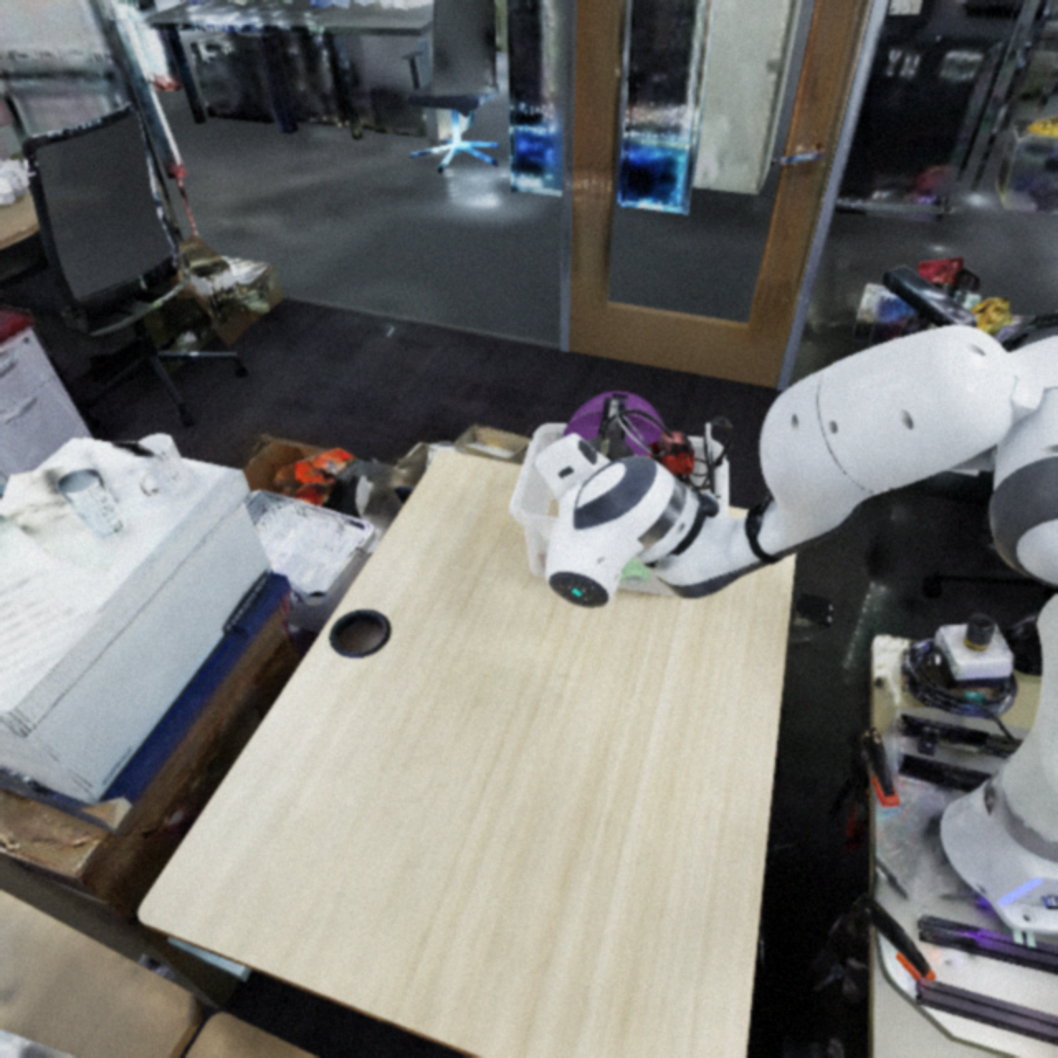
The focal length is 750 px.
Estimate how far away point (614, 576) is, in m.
0.80
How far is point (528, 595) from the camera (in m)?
1.20
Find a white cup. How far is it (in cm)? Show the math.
Location: (96, 495)
Edge pixels: (71, 472), (120, 534)
Size in pixels = sqrt((120 - 71)^2 + (534 - 472)^2) = 79 px
Actual size ≈ 11.0 cm
Distance from the camera = focal length * actual size / size in pixels = 750 * 11.0 / 79 = 104.4 cm
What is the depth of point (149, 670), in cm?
114.3
